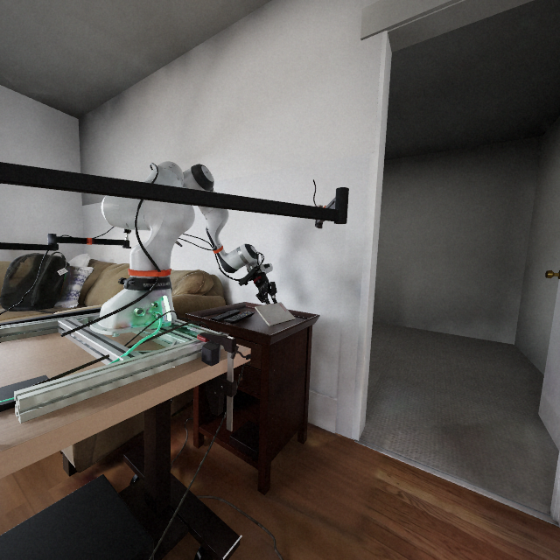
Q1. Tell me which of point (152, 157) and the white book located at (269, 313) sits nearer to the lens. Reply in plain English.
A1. Out of point (152, 157) and the white book located at (269, 313), closest to the camera is the white book located at (269, 313).

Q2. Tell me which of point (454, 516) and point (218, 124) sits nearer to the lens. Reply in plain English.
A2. Out of point (454, 516) and point (218, 124), closest to the camera is point (454, 516).

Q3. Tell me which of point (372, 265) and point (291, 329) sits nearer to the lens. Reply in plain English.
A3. Out of point (372, 265) and point (291, 329), closest to the camera is point (291, 329).

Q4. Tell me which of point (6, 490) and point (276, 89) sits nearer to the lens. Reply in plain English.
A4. Out of point (6, 490) and point (276, 89), closest to the camera is point (6, 490).

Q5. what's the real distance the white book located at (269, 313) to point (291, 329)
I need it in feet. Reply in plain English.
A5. The real-world distance between the white book located at (269, 313) and point (291, 329) is approximately 0.6 feet.

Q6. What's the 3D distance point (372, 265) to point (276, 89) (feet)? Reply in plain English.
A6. From point (372, 265) to point (276, 89) it is 3.8 feet.

